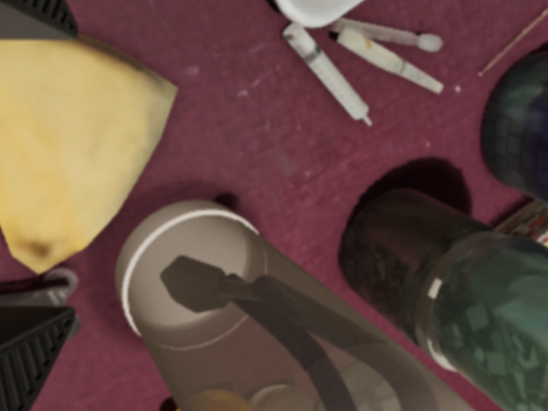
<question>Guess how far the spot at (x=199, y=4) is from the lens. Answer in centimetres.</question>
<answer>The spot at (x=199, y=4) sits about 39.9 centimetres away.</answer>
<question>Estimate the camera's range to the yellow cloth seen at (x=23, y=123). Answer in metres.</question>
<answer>The depth is 0.359 metres.</answer>
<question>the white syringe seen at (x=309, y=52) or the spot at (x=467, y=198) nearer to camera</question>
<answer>Pretty sure it's the white syringe seen at (x=309, y=52).</answer>
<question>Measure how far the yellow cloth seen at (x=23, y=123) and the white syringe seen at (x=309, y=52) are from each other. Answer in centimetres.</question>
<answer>Roughly 18.0 centimetres.</answer>
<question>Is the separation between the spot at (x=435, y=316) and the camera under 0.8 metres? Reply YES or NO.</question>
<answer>YES</answer>
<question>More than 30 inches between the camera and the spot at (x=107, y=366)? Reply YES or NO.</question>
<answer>NO</answer>
